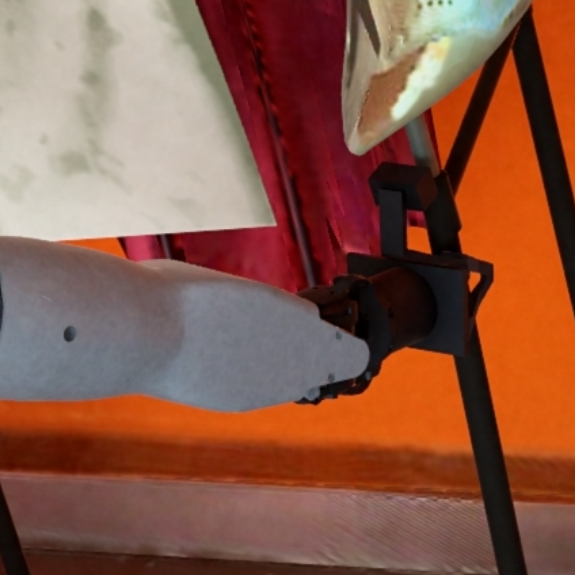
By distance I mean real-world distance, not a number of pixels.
* **spatial distance the spot at pixel (68, 288) to the spot at pixel (278, 84):** 0.62 m
* **the spot at pixel (38, 381) depth estimate:** 2.06 m
* **camera-nearest of the spot at pixel (551, 185) and the spot at pixel (374, 134):** the spot at pixel (374, 134)
* **the spot at pixel (454, 335) depth value:** 2.36 m
* **measured depth of the spot at pixel (278, 84):** 2.65 m
